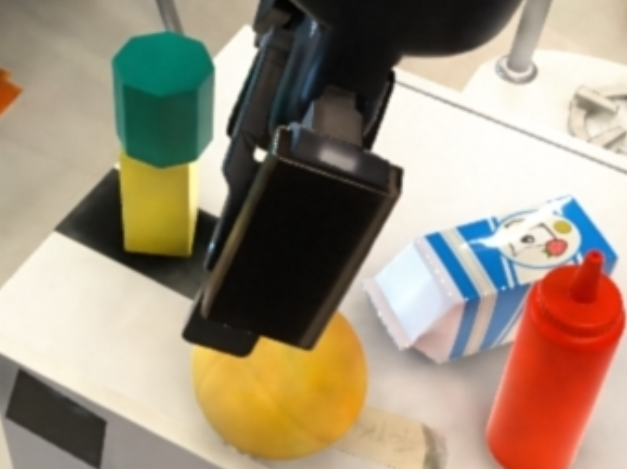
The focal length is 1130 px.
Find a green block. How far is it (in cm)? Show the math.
Position in the image: (167, 114)
Opposite edges: (163, 31), (163, 168)
Span in pixels = 168 − 31 = 137 px
True span ≈ 5.4 cm
Distance = focal length × true span ÷ span in pixels = 1130 × 5.4 ÷ 137 = 44.5 cm
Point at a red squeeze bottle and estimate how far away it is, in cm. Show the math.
Position in the image: (555, 393)
Opposite edges: (512, 348), (604, 379)
Span in pixels = √((604 − 512)² + (379 − 348)²) = 97 px
True span ≈ 3.4 cm
Distance = focal length × true span ÷ span in pixels = 1130 × 3.4 ÷ 97 = 39.6 cm
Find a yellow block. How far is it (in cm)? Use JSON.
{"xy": [169, 201], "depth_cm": 48.0}
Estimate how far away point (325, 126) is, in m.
0.27
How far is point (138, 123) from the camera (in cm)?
44.2
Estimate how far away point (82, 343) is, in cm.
47.6
